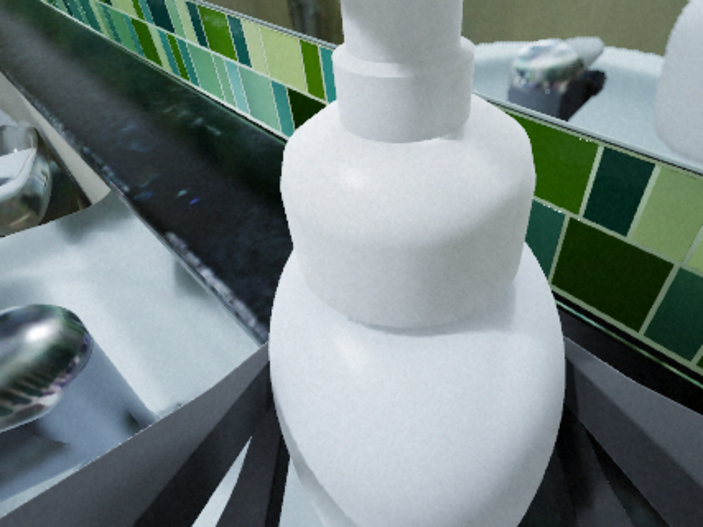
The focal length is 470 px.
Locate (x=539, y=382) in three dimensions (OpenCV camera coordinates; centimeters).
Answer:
(3.1, 2.0, 7.5)

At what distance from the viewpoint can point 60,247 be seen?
437 millimetres

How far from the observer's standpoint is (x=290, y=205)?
0.234 feet

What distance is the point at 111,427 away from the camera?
25.0 centimetres

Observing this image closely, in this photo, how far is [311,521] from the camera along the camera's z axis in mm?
247

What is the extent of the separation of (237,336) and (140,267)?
0.435 ft

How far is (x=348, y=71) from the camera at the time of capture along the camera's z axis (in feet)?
0.200

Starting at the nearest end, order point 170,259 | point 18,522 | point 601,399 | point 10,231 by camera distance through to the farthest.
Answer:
point 18,522 < point 601,399 < point 170,259 < point 10,231

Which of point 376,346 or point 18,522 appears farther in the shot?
point 376,346

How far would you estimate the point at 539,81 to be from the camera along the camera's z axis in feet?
0.599

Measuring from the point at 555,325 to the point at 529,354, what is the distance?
1.3cm

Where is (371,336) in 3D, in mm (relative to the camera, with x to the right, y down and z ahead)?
(3, 12, 76)

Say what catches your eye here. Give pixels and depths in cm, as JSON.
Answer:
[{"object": "white pump", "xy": [412, 180], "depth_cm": 6.1}]

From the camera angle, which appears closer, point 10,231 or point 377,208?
point 377,208

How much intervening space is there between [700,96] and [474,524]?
0.486ft

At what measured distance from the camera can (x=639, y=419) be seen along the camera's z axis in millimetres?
65

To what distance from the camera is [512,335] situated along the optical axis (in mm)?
76

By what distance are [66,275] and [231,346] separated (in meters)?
0.196
